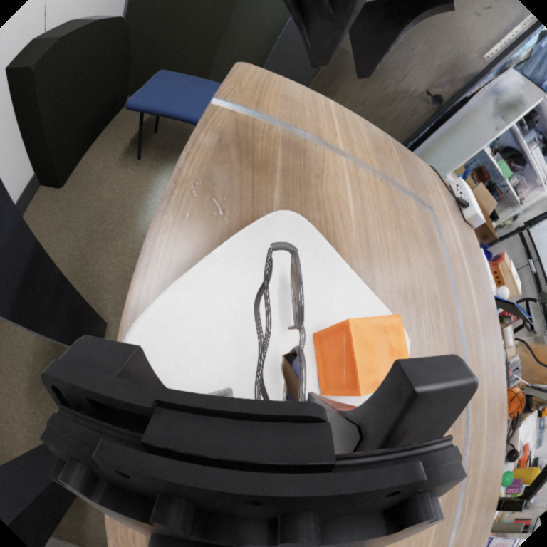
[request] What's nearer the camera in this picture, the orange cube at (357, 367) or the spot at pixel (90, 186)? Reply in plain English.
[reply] Of the orange cube at (357, 367) and the spot at pixel (90, 186), the camera is closer to the orange cube at (357, 367).
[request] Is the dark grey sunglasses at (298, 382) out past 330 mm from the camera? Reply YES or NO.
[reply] NO
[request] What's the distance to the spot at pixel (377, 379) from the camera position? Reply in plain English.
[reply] In this image, the depth of the spot at pixel (377, 379) is roughly 152 mm.
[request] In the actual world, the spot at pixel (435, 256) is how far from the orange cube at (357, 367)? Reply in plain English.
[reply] The distance from the spot at pixel (435, 256) to the orange cube at (357, 367) is 329 mm.
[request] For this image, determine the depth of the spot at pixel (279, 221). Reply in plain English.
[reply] The spot at pixel (279, 221) sits 221 mm from the camera.
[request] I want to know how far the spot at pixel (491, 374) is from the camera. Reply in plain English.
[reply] The spot at pixel (491, 374) appears at a camera distance of 348 mm.
